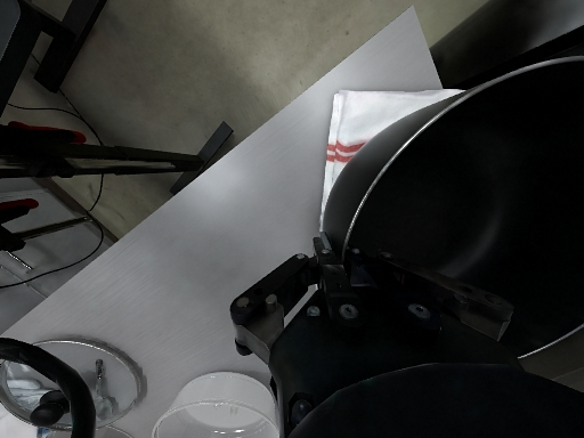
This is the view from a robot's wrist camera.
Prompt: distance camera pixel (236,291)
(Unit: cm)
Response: 32.1 centimetres

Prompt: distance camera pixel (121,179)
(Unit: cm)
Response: 112.7 centimetres

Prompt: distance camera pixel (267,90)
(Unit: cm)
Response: 100.5 centimetres

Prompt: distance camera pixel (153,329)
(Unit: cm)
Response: 34.1 centimetres

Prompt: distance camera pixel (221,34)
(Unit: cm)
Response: 92.4 centimetres

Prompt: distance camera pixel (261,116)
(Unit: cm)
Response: 104.4 centimetres

